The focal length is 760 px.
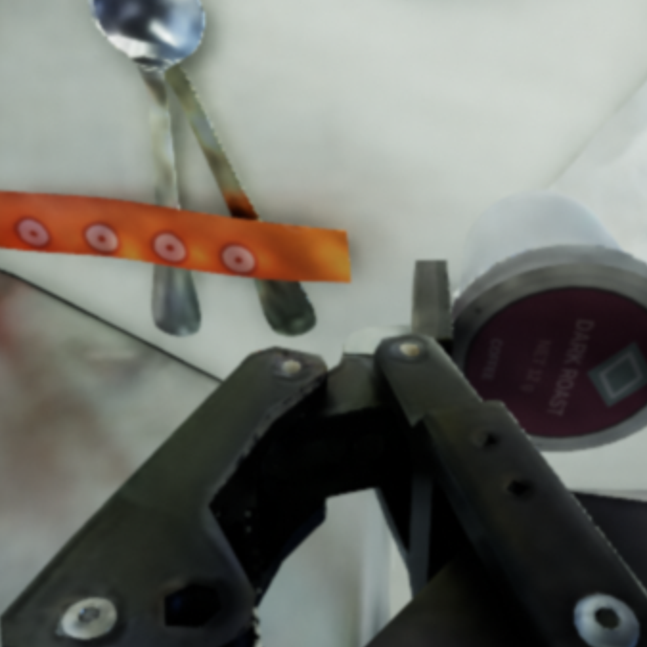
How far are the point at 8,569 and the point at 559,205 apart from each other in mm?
201

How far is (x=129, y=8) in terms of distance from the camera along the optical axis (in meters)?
0.234

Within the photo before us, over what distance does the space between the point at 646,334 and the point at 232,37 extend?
167 millimetres

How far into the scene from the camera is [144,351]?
1.107 ft

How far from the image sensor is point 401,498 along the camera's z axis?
0.417ft

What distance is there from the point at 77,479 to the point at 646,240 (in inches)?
8.69

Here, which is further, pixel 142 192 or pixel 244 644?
pixel 142 192

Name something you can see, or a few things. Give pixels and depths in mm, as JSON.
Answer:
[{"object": "metal spoon", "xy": [136, 4], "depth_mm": 234}]

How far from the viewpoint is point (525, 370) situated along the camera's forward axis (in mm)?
150

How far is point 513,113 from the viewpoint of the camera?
0.248 metres

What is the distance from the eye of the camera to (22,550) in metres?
0.265

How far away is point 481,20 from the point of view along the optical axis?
0.747ft

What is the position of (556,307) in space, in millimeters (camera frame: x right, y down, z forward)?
(44, -3, 140)

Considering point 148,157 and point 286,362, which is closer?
point 286,362

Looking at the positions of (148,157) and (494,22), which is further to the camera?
(148,157)

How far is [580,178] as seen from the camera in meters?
0.258

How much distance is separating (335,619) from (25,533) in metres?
0.119

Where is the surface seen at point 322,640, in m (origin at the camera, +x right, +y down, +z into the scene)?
(0.001, 0.116, 0.305)
